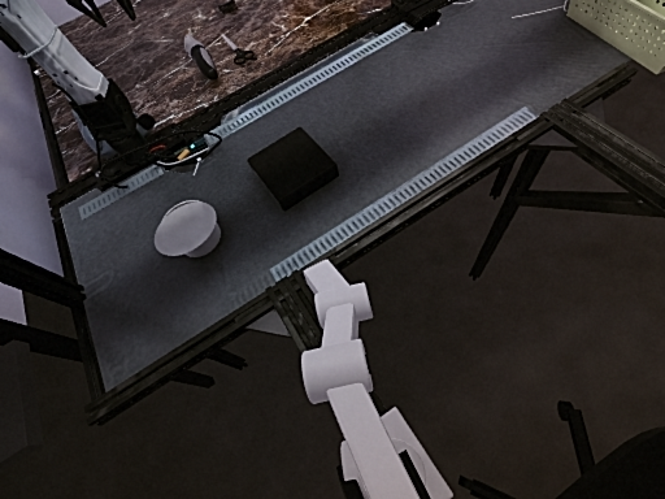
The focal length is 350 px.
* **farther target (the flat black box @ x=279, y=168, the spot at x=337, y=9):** The spot at x=337, y=9
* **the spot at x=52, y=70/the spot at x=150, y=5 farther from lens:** The spot at x=150, y=5
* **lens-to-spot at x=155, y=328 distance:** 573 millimeters
